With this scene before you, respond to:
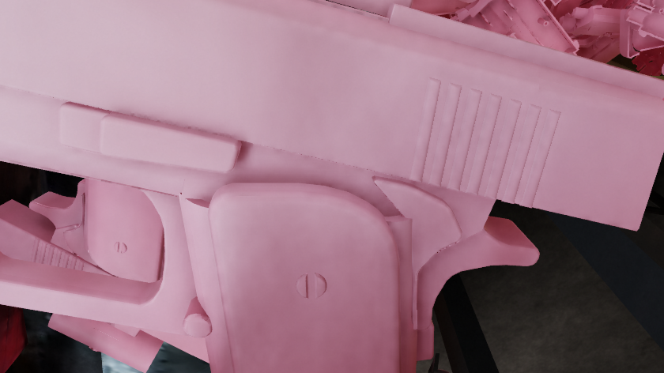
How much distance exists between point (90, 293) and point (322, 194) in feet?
0.160

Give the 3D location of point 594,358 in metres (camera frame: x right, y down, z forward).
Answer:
(0.821, 0.540, 1.450)

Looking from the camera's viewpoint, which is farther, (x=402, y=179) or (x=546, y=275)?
(x=546, y=275)

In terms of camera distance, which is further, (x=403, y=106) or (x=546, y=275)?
(x=546, y=275)

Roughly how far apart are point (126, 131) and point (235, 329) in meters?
0.034

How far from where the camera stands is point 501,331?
140.4cm

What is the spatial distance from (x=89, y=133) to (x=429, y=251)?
53 mm

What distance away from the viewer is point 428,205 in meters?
0.069

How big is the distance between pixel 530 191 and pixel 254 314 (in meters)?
0.046

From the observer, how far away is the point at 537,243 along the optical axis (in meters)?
1.261

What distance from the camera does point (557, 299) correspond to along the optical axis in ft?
4.418

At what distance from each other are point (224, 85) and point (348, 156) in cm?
2.0

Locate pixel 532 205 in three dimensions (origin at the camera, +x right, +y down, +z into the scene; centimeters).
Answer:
(3.1, 0.3, 7.0)

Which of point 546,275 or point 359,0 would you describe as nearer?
point 359,0

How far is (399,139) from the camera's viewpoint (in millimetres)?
64

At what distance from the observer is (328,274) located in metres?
0.066

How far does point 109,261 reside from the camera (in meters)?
0.161

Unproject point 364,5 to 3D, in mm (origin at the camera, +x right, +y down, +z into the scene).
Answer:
(5, -25, 63)

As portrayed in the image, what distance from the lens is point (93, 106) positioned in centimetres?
6.0

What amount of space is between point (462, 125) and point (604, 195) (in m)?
0.026

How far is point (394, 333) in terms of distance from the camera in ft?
0.239
